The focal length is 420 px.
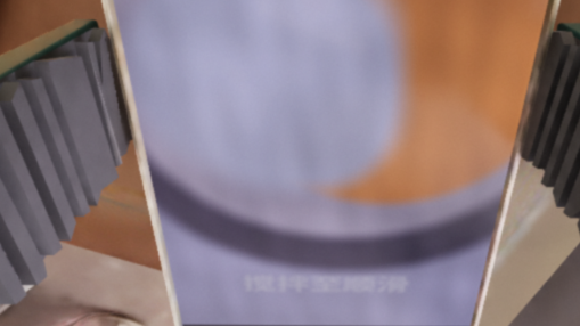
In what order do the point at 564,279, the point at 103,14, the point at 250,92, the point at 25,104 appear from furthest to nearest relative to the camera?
the point at 564,279 > the point at 103,14 > the point at 250,92 > the point at 25,104

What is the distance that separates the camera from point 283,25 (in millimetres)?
71

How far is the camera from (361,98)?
0.077 metres

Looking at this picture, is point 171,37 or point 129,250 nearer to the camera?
point 171,37

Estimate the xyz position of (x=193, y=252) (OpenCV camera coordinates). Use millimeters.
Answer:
(-22, 20, 98)

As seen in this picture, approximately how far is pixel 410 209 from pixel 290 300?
38 mm

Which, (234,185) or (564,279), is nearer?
(234,185)

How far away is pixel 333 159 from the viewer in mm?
83

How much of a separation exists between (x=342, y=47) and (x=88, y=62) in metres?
0.042

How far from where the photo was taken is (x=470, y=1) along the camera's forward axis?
0.067 metres

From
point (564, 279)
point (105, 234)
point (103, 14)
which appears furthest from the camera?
point (564, 279)

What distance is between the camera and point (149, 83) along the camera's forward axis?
7.8cm

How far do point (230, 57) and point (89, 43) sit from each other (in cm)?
2.2

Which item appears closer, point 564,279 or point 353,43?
point 353,43

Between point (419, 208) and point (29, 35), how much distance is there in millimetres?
159

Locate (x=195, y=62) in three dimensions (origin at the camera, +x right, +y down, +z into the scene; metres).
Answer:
(-0.017, -0.018, 0.076)

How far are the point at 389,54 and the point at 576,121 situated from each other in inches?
1.24

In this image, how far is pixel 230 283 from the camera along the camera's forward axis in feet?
0.333

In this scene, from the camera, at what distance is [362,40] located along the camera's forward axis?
0.234 ft

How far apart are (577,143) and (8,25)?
187 mm

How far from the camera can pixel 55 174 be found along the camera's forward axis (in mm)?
61

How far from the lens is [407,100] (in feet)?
0.250

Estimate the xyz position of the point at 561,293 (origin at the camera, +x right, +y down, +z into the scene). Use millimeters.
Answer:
(167, 80, 251)
